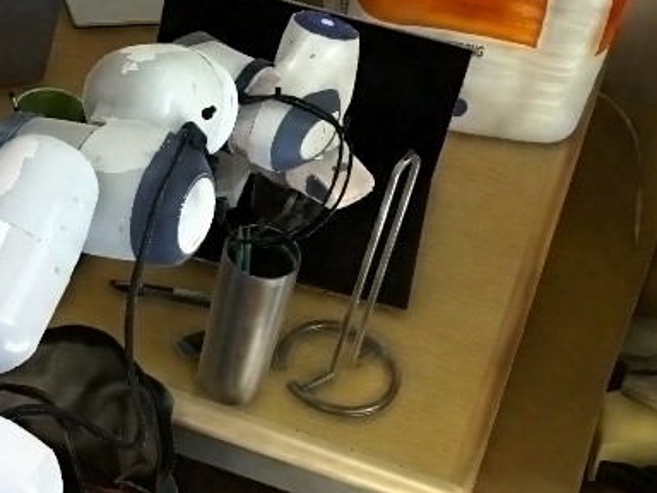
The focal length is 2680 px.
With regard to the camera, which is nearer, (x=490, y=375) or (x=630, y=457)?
(x=490, y=375)

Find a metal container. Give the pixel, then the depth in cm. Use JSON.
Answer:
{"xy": [257, 295], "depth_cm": 268.0}

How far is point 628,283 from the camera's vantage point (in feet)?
10.564

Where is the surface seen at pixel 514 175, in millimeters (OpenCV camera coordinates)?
(219, -84, 3162)

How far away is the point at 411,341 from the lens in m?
2.922

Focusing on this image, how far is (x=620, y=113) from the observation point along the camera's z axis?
133.88 inches

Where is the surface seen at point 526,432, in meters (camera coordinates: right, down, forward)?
(0.221, 0.207, 2.986)

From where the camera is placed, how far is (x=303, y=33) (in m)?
2.690

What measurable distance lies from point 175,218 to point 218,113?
7.06 inches

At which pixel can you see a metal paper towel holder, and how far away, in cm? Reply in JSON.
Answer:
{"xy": [283, 358], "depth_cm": 284.6}

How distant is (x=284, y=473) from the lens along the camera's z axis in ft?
9.267

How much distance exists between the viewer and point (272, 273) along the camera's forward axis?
108.28 inches

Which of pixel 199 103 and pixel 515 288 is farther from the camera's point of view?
pixel 515 288

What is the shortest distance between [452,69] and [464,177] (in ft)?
0.700

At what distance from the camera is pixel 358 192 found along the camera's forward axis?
2760 mm

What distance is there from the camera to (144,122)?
2.334m

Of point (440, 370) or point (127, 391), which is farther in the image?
point (440, 370)

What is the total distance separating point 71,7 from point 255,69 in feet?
1.972

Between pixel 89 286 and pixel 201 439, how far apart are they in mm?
209
